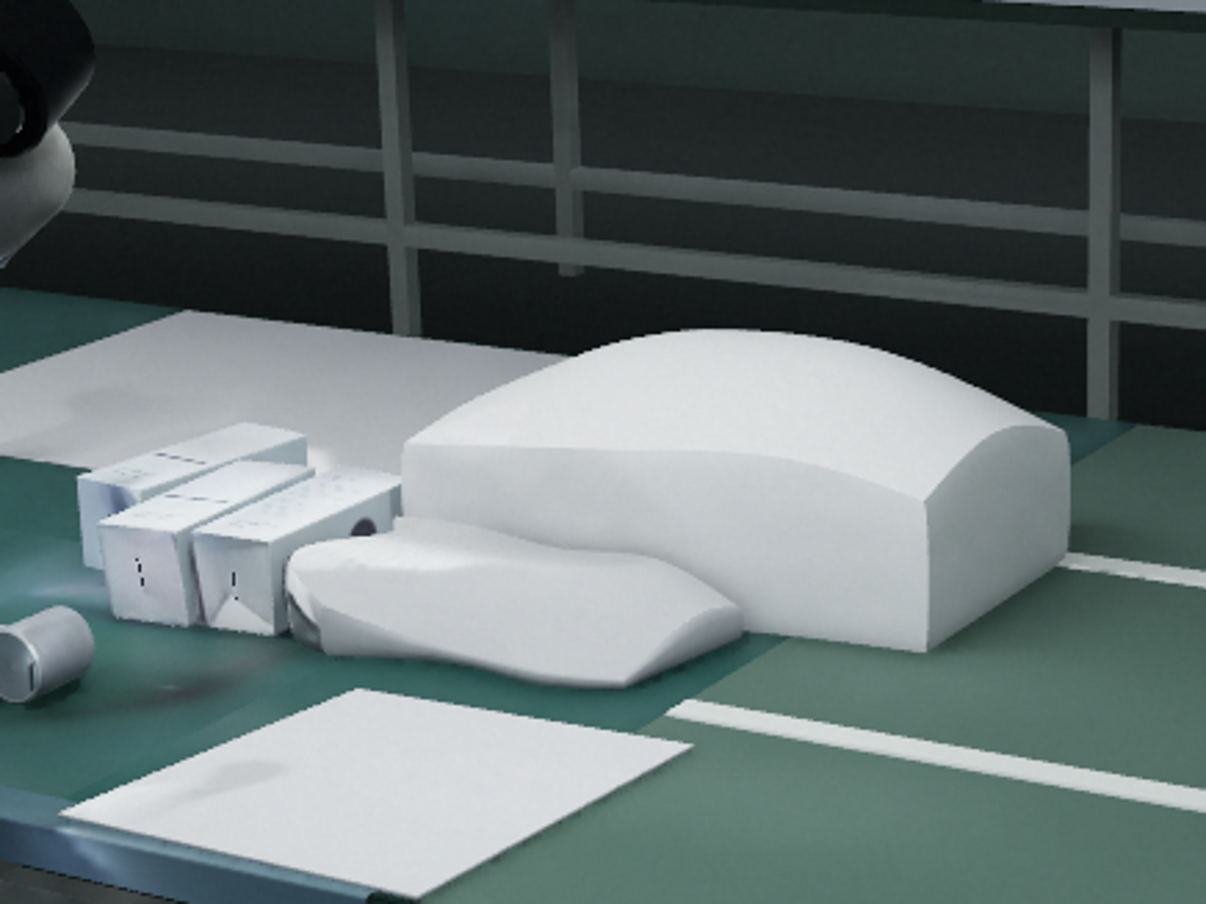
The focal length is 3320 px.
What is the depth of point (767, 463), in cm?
229.3
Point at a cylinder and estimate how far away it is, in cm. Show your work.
Position in the image: (40, 659)
Edges: (29, 617), (54, 688)
Apparent size = √((54 − 29)² + (688 − 617)²) = 75 px
True size ≈ 5.1 cm
Distance from the camera = focal length × true size ÷ apparent size = 3320 × 5.1 ÷ 75 = 225.8 cm
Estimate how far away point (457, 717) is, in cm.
217.8
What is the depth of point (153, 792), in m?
2.066
